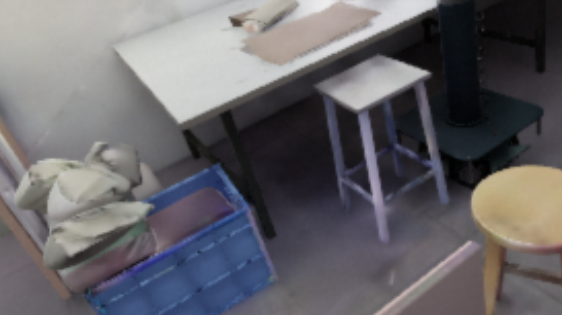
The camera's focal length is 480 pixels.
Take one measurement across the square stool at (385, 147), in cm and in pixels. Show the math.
Actual span ~ 44.1 cm
Edges: (335, 160), (435, 135)
Span in the image = sqrt((435 - 335)**2 + (160 - 135)**2) = 103 px
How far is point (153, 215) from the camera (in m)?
1.90
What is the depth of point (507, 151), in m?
2.15
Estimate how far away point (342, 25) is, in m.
2.01
